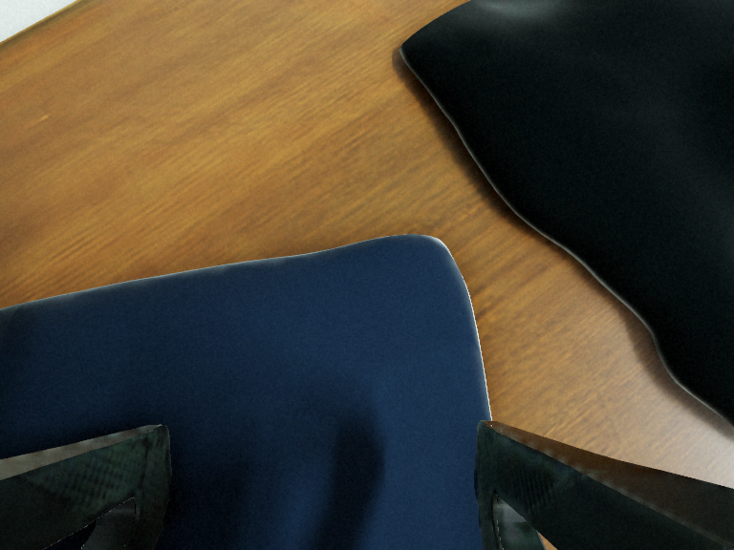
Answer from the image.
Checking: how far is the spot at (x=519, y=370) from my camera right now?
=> 15.4 cm.
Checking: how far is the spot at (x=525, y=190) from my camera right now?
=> 16.4 cm.
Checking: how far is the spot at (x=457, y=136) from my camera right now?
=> 18.6 cm.
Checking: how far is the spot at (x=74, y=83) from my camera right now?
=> 21.2 cm.
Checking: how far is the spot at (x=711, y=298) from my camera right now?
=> 14.3 cm.
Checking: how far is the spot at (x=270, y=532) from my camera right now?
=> 9.4 cm.
